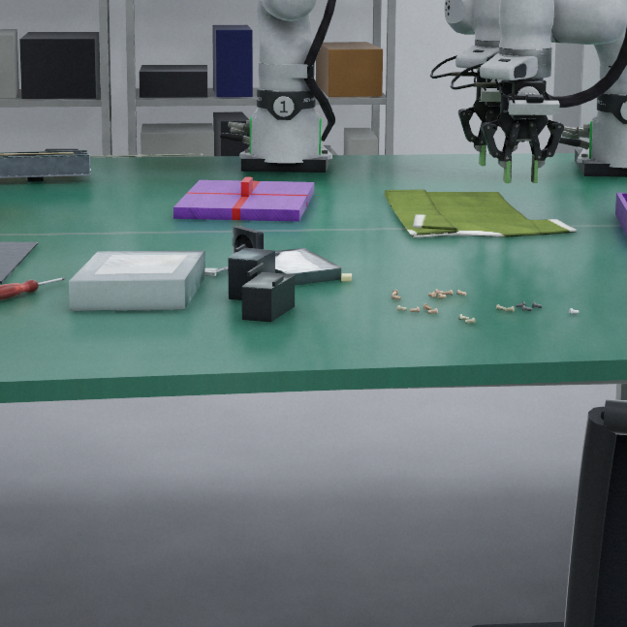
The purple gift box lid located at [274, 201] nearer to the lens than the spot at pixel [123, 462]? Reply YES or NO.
YES
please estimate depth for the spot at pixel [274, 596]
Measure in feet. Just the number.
10.4
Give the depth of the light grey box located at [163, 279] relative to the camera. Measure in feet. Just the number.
7.3
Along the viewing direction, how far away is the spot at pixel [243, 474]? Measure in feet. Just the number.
12.6
